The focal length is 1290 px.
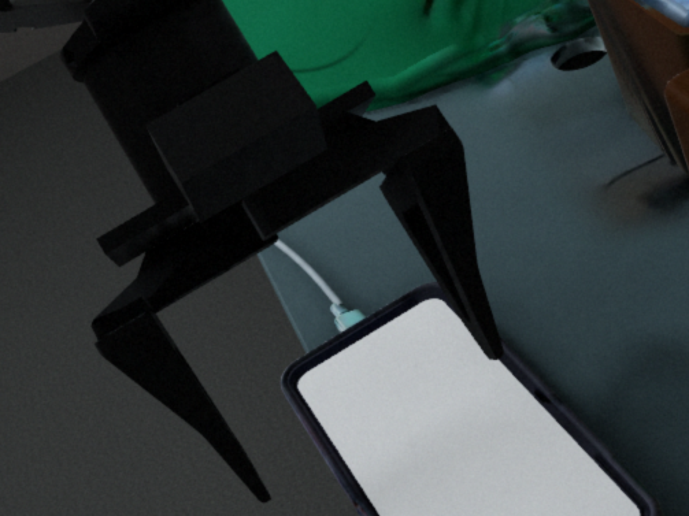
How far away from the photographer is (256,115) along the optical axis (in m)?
0.35

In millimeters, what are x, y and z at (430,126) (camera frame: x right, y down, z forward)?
(28, -43, 423)

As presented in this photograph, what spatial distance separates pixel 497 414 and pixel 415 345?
0.06 meters

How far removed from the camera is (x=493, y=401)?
46.5 cm

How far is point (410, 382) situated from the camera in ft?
1.60

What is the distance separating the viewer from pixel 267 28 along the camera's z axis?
2.396 feet

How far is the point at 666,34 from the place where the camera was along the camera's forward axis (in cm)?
47.3

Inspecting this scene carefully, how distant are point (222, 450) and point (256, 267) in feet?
5.13

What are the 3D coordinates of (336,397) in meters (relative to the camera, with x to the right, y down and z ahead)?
(-0.003, 0.053, 0.499)

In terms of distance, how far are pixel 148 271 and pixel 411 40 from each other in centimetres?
26.0

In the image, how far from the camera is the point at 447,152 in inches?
16.62

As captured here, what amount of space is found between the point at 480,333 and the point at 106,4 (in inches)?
6.59

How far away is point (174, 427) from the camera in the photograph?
176.1cm

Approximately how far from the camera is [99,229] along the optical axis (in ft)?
7.45
